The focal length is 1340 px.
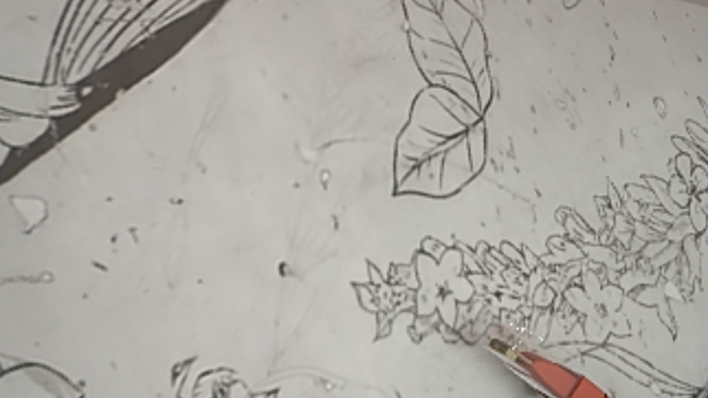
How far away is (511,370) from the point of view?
327 millimetres

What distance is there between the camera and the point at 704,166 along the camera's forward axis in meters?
0.401

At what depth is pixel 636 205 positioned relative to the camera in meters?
0.376

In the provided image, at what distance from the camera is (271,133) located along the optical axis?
304 mm

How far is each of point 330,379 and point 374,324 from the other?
0.75 inches

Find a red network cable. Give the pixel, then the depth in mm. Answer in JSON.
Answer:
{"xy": [546, 374], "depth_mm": 314}

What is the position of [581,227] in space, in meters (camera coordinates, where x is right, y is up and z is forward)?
(0.061, -0.008, 0.359)

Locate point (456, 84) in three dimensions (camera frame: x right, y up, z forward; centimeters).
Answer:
(2.6, 2.9, 34.6)

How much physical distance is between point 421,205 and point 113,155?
0.083 meters

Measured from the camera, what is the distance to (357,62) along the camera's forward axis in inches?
12.89

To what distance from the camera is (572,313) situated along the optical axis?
1.136 ft

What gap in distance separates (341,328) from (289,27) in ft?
0.240

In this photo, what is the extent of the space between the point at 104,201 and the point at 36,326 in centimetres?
3.1

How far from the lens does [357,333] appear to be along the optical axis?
0.989 feet

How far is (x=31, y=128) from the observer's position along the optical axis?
0.877 ft
